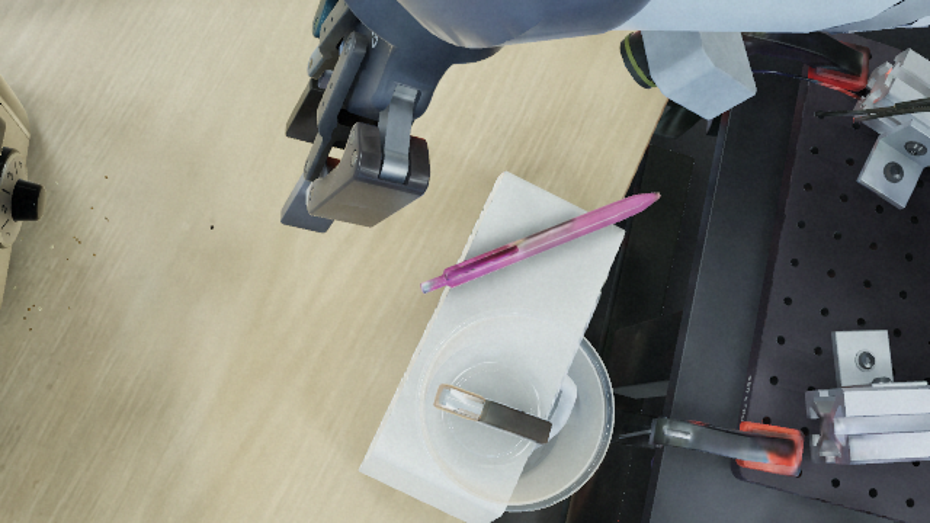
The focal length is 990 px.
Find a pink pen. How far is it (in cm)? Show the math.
Location: (455, 270)
Edge pixels: (421, 289), (659, 195)
Apparent span = √((659 − 421)² + (289 − 195)²) = 256 px
True span ≈ 14.2 cm
Depth = focal length × true span / apparent span = 990 × 14.2 / 256 = 54.9 cm
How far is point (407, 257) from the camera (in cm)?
58.2
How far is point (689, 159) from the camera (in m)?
1.378
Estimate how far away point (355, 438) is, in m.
0.559
